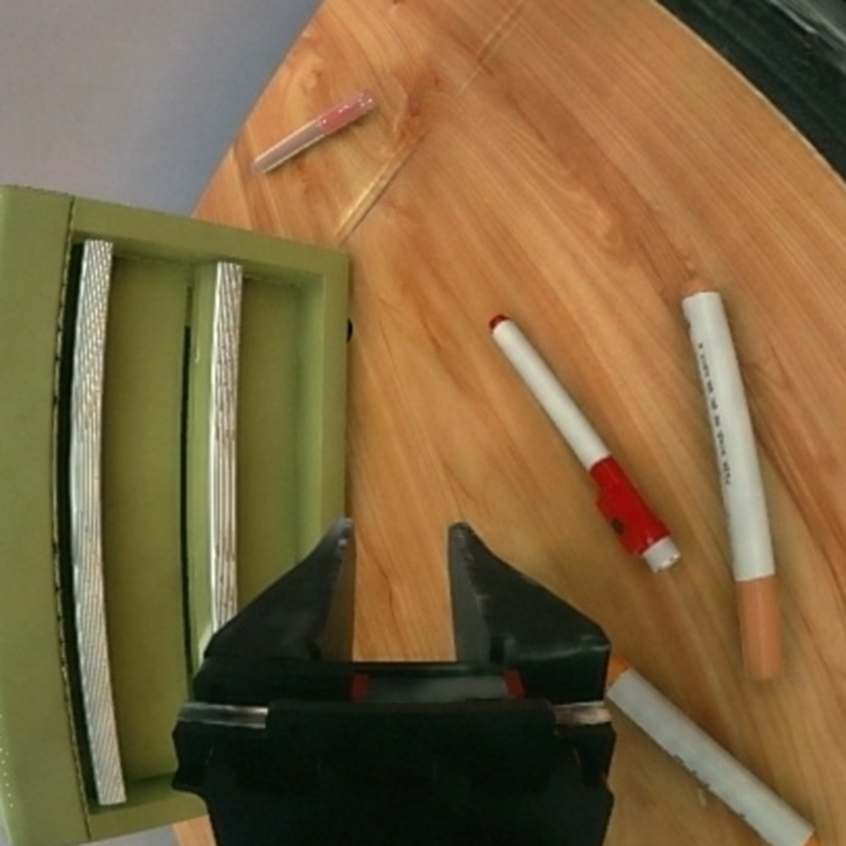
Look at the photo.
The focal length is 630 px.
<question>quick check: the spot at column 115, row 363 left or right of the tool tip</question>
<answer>Left</answer>
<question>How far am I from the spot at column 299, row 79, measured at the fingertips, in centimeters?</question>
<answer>33.5 centimeters</answer>
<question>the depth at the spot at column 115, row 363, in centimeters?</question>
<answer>25.3 centimeters</answer>
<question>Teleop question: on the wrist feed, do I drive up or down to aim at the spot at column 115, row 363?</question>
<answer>Up</answer>
